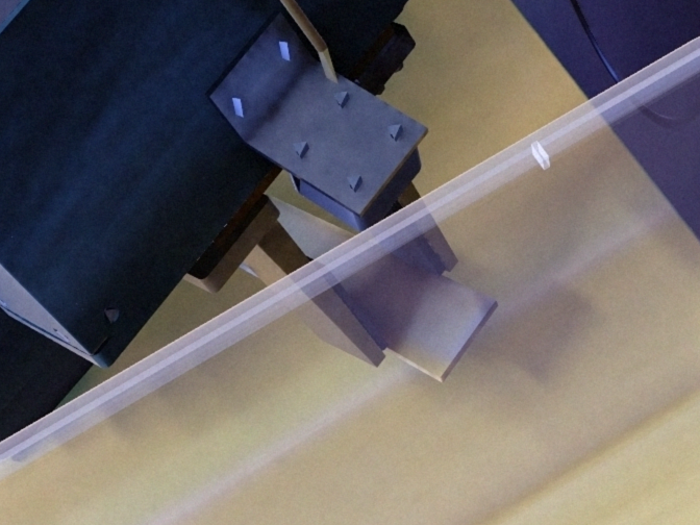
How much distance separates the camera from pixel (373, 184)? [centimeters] 46.7 cm.
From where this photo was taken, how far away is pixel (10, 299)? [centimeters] 47.5 cm.
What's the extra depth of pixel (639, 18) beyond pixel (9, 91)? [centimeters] 58.1 cm.
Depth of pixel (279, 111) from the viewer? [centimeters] 47.8 cm.
